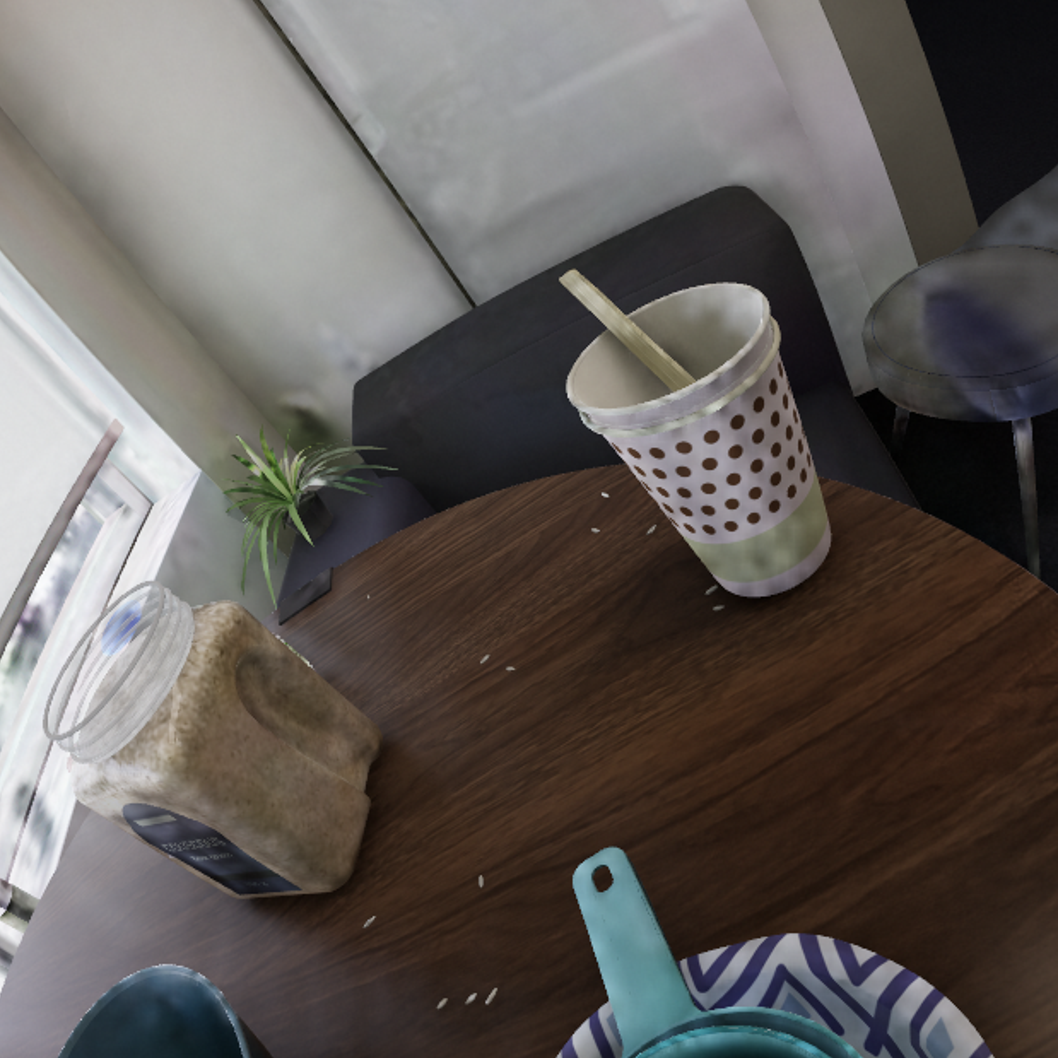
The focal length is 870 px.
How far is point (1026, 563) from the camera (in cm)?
161.9
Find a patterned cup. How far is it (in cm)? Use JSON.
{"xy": [752, 535], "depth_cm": 35.3}
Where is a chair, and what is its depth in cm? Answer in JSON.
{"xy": [1045, 288], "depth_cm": 140.1}
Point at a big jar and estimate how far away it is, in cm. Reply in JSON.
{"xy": [180, 768], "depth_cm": 32.5}
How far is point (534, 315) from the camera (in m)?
1.539
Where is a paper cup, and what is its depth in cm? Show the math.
Location: (728, 329)
Edges: (572, 404), (768, 306)
Size in the image = sqrt((768 - 572)**2 + (404 - 306)**2) = 219 px
Real size ~ 8.4 cm
Distance = focal length * real size / size in the image = 870 * 8.4 / 219 = 33.4 cm
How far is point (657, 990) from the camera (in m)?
0.236
